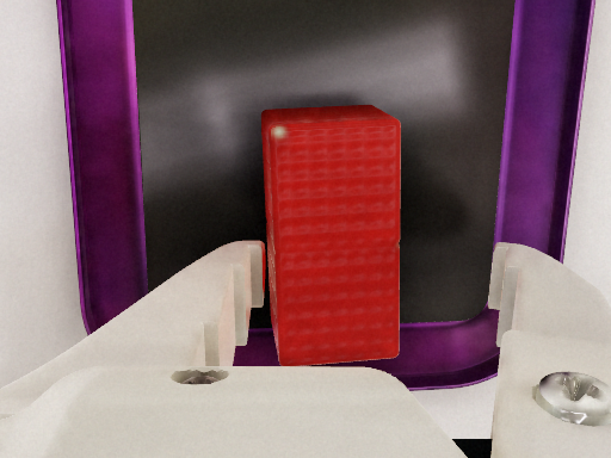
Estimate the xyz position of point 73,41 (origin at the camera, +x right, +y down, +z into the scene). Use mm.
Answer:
(-37, -30, 115)

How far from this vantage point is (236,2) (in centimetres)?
12.0

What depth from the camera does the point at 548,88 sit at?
0.422 ft

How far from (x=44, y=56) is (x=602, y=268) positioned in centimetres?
11.3

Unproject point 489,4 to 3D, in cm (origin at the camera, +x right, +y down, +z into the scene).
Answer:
(3.2, -3.9, 12.6)

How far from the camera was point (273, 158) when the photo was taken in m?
0.108

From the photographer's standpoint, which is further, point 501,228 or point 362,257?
point 501,228

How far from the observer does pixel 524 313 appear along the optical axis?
0.090 m

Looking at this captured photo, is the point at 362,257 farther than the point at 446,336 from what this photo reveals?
No

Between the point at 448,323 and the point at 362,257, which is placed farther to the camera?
the point at 448,323

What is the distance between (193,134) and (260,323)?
0.126ft

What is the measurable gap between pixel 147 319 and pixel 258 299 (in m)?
0.033

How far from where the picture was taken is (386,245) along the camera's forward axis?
11.4 centimetres

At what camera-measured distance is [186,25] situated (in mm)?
120

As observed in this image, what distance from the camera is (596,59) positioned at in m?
0.132

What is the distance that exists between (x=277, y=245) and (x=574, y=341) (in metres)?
0.058

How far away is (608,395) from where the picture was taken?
4.6 cm
